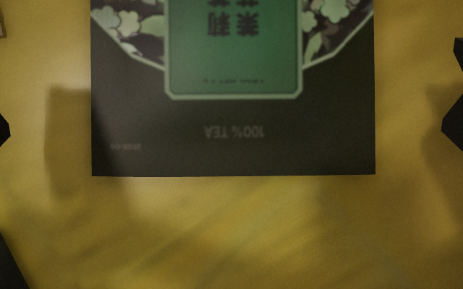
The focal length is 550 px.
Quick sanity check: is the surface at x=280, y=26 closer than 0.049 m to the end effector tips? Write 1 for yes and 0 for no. 1
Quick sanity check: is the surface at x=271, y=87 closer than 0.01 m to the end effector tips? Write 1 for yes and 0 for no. 0
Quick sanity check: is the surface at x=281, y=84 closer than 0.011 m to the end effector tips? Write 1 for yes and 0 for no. 0
